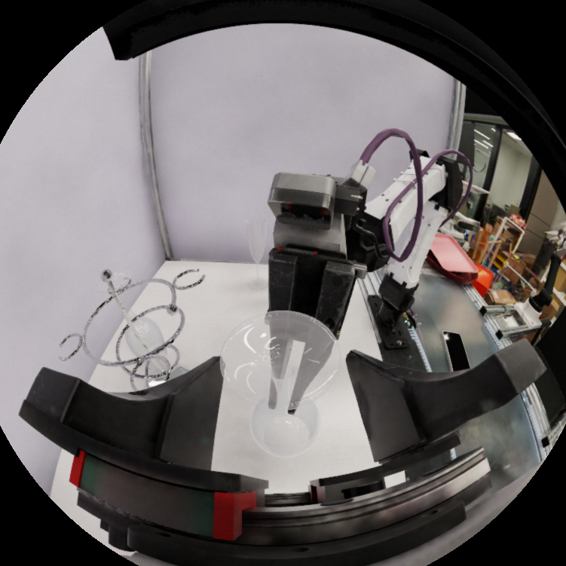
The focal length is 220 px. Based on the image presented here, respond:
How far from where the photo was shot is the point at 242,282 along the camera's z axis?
674 millimetres

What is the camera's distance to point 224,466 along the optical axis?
0.269m

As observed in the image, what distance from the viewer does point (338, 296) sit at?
15.3 cm

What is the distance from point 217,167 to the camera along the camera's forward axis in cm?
61.4

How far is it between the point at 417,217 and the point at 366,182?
2.97 inches

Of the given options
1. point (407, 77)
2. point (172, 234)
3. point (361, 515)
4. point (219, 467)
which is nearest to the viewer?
point (361, 515)

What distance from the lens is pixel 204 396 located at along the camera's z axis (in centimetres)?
9.8

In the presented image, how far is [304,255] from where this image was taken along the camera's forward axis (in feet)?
0.528

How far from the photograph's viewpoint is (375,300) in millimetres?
610

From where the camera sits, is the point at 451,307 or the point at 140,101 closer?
the point at 140,101

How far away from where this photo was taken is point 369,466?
0.884 feet

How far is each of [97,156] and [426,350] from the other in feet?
3.300

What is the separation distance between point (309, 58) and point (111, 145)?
61.2 cm

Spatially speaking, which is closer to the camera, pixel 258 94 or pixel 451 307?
pixel 258 94

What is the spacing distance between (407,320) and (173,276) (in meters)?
0.763

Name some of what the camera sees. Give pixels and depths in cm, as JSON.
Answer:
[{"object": "phone", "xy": [457, 356], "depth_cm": 43.5}, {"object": "pink tray", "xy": [449, 261], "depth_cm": 77.5}, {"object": "wine glass rack", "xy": [105, 276], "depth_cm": 17.2}]

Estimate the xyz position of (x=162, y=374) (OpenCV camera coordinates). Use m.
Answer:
(-0.165, 0.124, 0.247)

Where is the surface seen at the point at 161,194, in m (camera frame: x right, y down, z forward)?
(-0.441, -0.322, 0.663)
